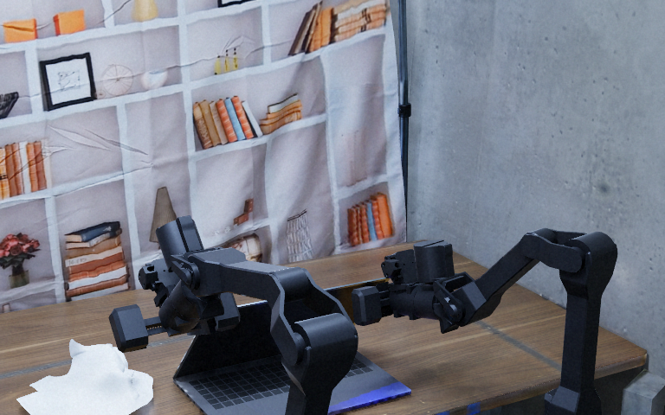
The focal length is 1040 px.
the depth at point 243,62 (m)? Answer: 2.27 metres, roughly.
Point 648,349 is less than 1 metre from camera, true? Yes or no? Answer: No.
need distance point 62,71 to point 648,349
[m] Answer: Around 1.28 metres, point to point.
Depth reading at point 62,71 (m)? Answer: Looks like 2.04 metres.
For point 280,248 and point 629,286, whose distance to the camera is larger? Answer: Point 280,248 is the more distant one.
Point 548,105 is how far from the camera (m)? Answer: Roughly 2.26 metres.
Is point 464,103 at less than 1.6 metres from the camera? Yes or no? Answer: No.
